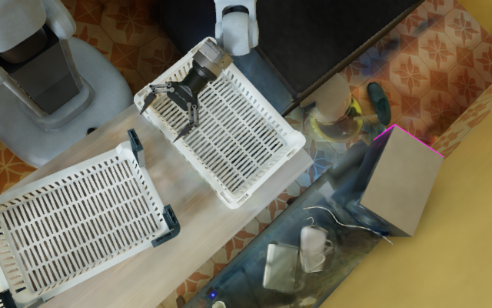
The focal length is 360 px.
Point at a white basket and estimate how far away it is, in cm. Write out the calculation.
Pixel: (23, 299)
Opposite edges: (51, 174), (94, 274)
Size in the image = √((94 − 51)² + (274 − 174)²) = 109 px
Physical size ≈ 28.9 cm
Depth = focal length × physical size ÷ size in the image = 360 × 28.9 ÷ 109 = 95.4 cm
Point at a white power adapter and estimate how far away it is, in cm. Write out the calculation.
Pixel: (320, 242)
Opposite edges: (317, 225), (317, 271)
Size in the image = 271 − 225 = 46 px
Physical size ≈ 18.0 cm
Depth = focal length × physical size ÷ size in the image = 360 × 18.0 ÷ 46 = 140.9 cm
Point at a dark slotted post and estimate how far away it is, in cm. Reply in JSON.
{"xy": [134, 142], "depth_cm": 79.9}
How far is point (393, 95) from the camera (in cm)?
222.9
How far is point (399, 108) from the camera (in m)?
2.22
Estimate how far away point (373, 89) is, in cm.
203.7
